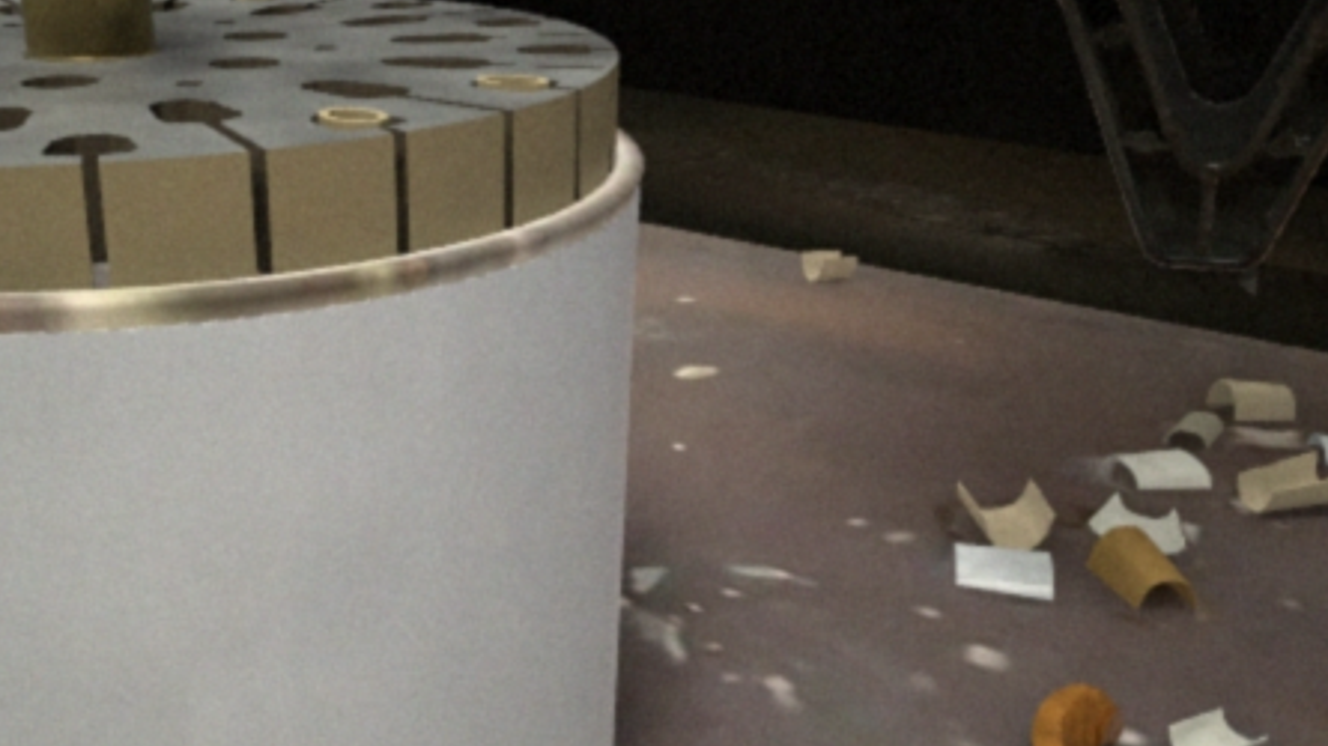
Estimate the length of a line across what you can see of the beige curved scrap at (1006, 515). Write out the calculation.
Actual span ≈ 1.5 cm
Edge pixels: (973, 518), (1052, 511)
Span in pixels = √((1052 − 973)² + (518 − 511)²) = 79 px
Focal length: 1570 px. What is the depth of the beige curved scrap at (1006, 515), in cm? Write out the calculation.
Distance from the camera = focal length × actual span / span in pixels = 1570 × 1.5 / 79 = 29.8 cm
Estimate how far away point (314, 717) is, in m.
0.15
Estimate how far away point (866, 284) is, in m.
0.44
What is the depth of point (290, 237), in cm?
13.8
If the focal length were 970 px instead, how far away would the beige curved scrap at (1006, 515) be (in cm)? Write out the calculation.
Distance from the camera = focal length × actual span / span in pixels = 970 × 1.5 / 79 = 18.4 cm
